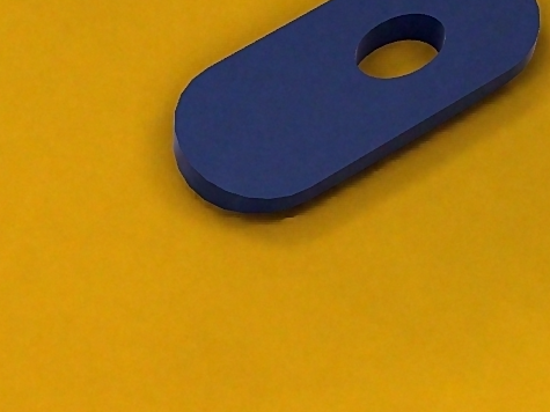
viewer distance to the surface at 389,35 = 513mm.
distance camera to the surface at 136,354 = 486mm.
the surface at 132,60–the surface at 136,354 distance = 47mm.
